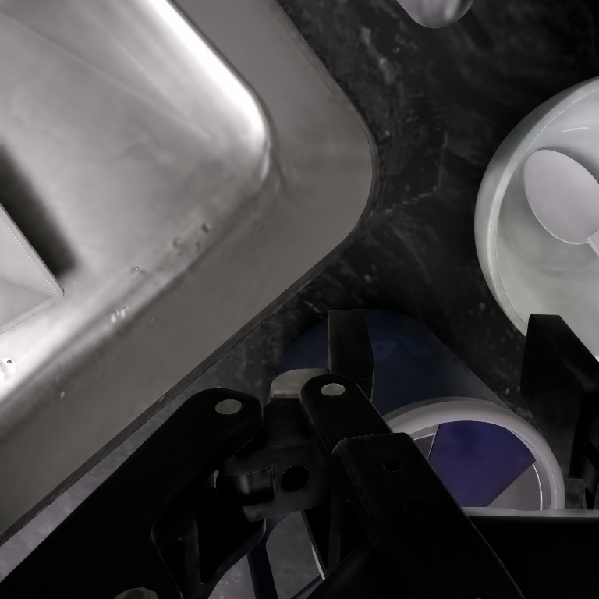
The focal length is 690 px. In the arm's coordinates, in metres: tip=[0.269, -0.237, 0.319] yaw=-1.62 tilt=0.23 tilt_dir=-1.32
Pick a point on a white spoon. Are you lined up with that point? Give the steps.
White spoon: pixel (575, 221)
Where the gripper would land: (269, 182)
Error right in the image ≈ 0.111 m
Error up in the image ≈ 0.003 m
Image right, in the arm's axes = (cos(yaw), sin(yaw)) = (cos(-1.62), sin(-1.62)) = (-0.049, -0.999)
Image up, in the arm's axes = (-sin(yaw), cos(yaw)) = (0.999, -0.049)
Move = error right · image right + error up · image up = 0.111 · (-0.049, -0.999) + 0.003 · (0.999, -0.049) = (-0.002, -0.111) m
Target = tip + move = (0.269, -0.237) + (-0.002, -0.111) = (0.267, -0.348) m
Distance to move = √((-0.002)² + (-0.111)²) = 0.111 m
Lined up (within 0.02 m)? 0.111 ≥ 0.02, so no
